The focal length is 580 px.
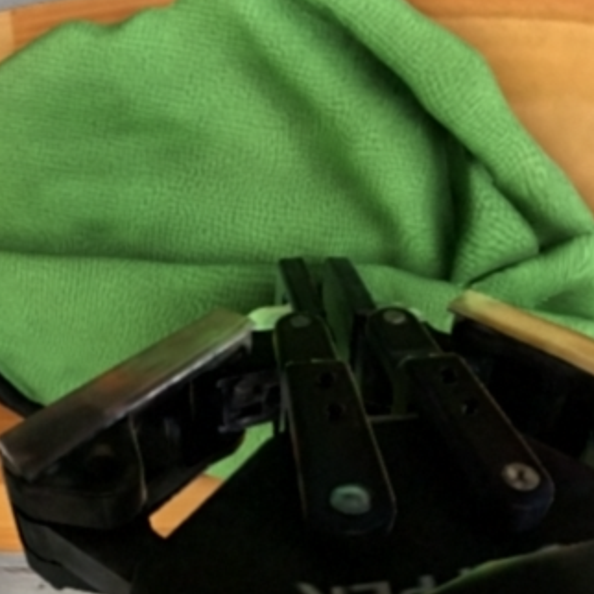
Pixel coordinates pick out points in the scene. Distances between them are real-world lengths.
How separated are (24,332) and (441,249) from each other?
144mm

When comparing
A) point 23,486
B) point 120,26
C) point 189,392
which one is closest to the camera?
point 23,486

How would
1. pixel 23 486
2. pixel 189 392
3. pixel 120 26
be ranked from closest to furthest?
pixel 23 486 < pixel 189 392 < pixel 120 26

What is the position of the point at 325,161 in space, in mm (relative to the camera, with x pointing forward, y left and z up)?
(186, -10, 44)

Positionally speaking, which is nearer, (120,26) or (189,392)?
(189,392)

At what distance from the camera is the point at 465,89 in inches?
6.46

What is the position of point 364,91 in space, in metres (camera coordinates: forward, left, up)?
(0.174, -0.022, 0.064)

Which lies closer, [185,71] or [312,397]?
[312,397]

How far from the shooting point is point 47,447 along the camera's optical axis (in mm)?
78

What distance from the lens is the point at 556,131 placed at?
19.9cm

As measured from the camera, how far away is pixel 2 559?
0.253 meters

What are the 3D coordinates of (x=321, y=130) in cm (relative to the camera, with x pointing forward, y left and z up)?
(18.0, -0.9, 5.3)

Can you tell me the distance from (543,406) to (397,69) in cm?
10.6

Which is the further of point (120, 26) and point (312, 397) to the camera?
point (120, 26)

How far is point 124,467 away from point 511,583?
0.188 ft

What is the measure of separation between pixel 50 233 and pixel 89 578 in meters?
0.136

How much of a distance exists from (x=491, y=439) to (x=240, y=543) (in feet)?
0.134

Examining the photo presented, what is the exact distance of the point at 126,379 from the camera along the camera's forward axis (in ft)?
0.314

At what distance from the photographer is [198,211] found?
18.3cm

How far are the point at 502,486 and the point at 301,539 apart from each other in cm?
2.9

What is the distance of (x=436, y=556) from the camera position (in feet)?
0.238

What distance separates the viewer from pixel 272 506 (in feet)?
0.263

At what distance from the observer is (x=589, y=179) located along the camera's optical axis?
0.210 meters
